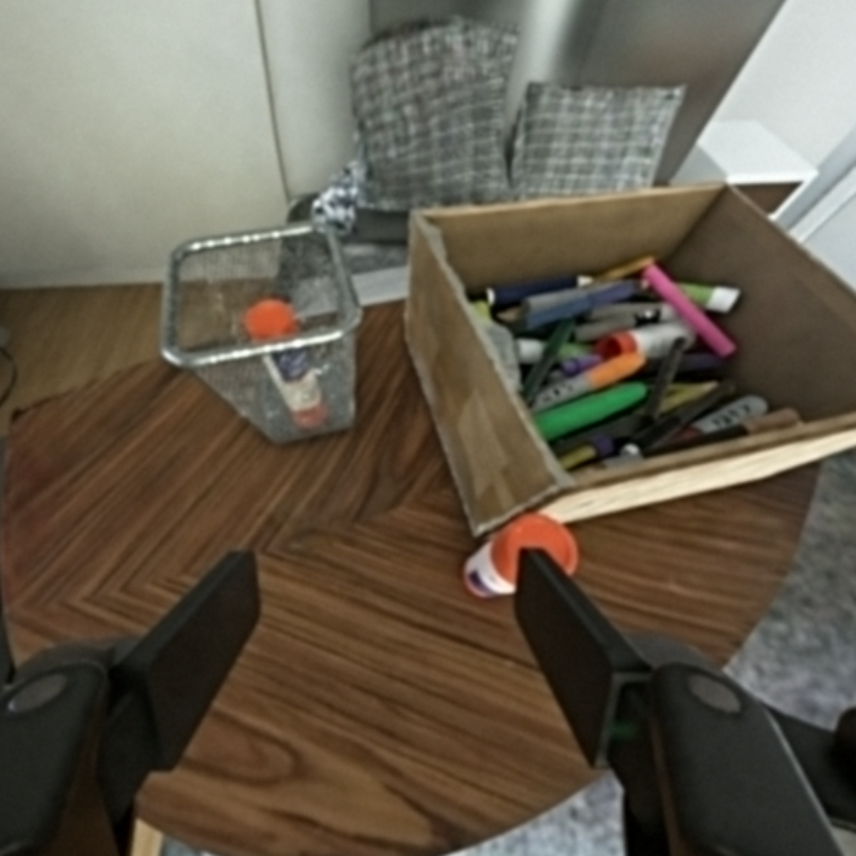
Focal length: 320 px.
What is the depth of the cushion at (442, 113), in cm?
96.6
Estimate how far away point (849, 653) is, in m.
0.633
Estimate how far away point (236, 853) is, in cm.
15.8
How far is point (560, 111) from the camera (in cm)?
103.1
